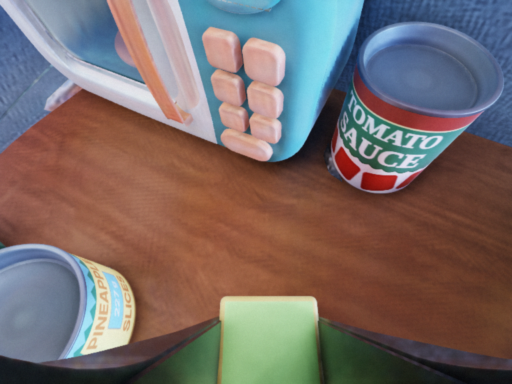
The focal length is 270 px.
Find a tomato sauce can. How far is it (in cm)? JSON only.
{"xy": [431, 83], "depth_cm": 14.3}
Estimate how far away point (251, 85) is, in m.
0.132
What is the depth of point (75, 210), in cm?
19.5
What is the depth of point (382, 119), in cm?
13.8
